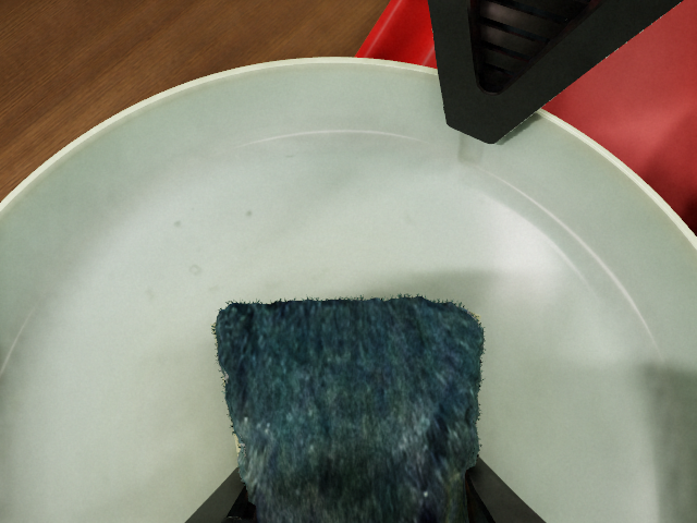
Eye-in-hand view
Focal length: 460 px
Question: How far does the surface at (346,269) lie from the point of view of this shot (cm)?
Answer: 12.1 cm.

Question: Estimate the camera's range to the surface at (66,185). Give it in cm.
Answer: 11.8 cm.

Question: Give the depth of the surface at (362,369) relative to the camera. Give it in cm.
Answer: 8.2 cm.

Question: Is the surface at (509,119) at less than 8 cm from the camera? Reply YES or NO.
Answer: NO.

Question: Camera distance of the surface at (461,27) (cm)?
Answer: 9.7 cm.

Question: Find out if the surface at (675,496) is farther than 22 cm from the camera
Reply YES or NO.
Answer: NO.

